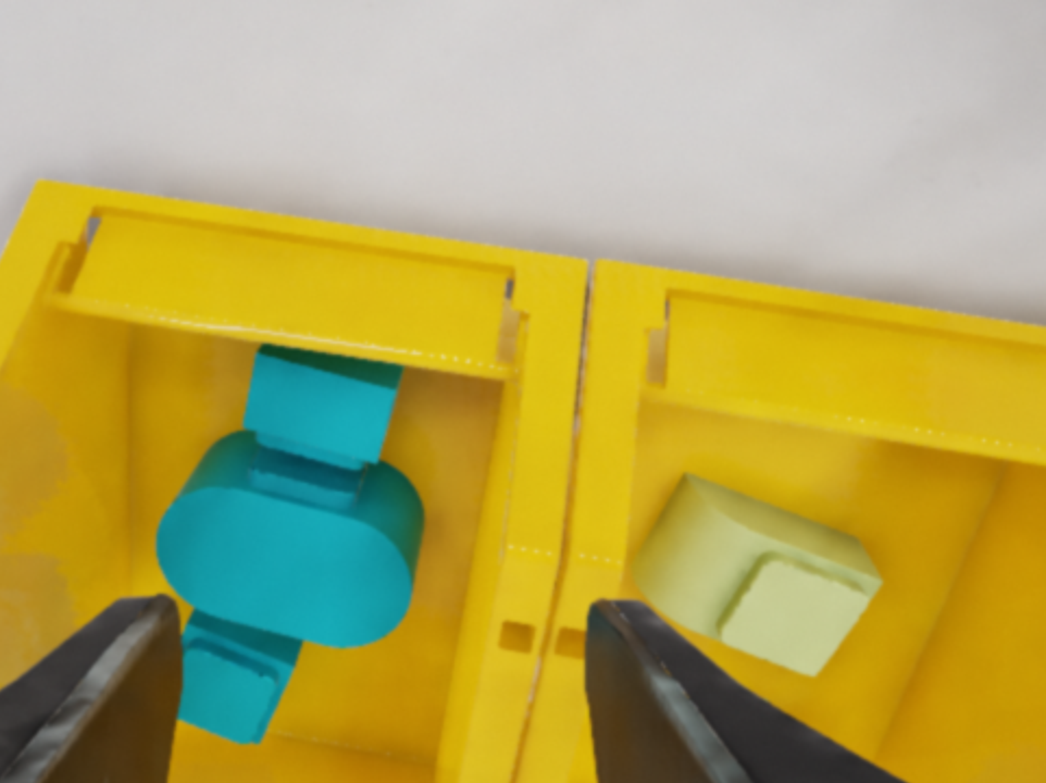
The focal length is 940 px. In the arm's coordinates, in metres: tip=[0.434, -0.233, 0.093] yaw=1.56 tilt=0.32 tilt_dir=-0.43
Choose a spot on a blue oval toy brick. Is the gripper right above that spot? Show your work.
Blue oval toy brick: pixel (301, 520)
Spot straight below the gripper: (457, 334)
Offset right in the image ≈ -0.034 m
Offset up in the image ≈ -0.036 m
Image right, in the arm's axes = (cos(yaw), sin(yaw)) = (cos(1.56), sin(1.56)) = (0.011, 1.000)
Image up, in the arm's axes = (-sin(yaw), cos(yaw)) = (-1.000, 0.011)
Move = offset right × image right + offset up × image up = -0.034 × (0.011, 1.000) + (-0.036) × (-1.000, 0.011) = (0.036, -0.034) m
New position = tip + move = (0.434, -0.233) + (0.036, -0.034) = (0.470, -0.267) m
Distance to move = √(0.036² + (-0.034)²) = 0.050 m
Lined up (within 0.02 m)? 0.050 ≥ 0.02, so no
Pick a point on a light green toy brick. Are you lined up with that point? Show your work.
Light green toy brick: pixel (818, 581)
Spot straight below the gripper: (457, 334)
Offset right in the image ≈ 0.087 m
Offset up in the image ≈ -0.048 m
Image right, in the arm's axes = (cos(yaw), sin(yaw)) = (cos(1.56), sin(1.56)) = (0.011, 1.000)
Image up, in the arm's axes = (-sin(yaw), cos(yaw)) = (-1.000, 0.011)
Move = offset right × image right + offset up × image up = 0.087 × (0.011, 1.000) + (-0.048) × (-1.000, 0.011) = (0.049, 0.086) m
New position = tip + move = (0.434, -0.233) + (0.049, 0.086) = (0.483, -0.147) m
Distance to move = √(0.049² + 0.086²) = 0.099 m
Lined up (within 0.02 m)? 0.099 ≥ 0.02, so no
